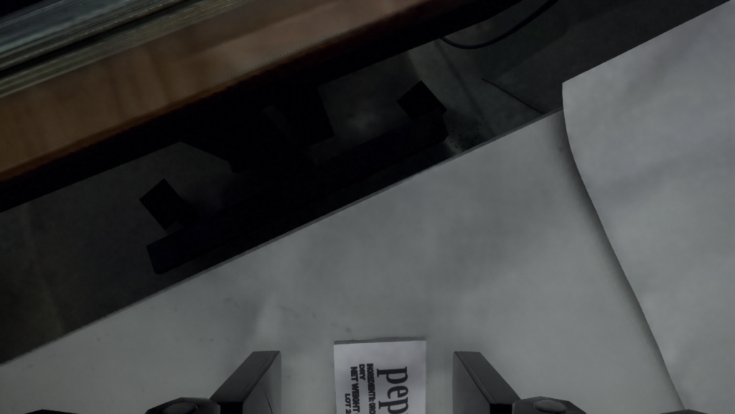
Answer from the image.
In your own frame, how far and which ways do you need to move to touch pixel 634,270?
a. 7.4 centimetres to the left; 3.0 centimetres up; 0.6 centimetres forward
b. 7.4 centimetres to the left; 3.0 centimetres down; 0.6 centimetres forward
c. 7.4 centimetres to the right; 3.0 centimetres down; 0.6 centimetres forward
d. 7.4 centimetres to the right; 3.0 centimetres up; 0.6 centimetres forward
d.
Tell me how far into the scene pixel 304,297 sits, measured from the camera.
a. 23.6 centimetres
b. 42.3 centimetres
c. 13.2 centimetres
c.
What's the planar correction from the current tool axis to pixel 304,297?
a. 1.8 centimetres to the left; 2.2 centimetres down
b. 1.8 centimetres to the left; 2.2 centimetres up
b.
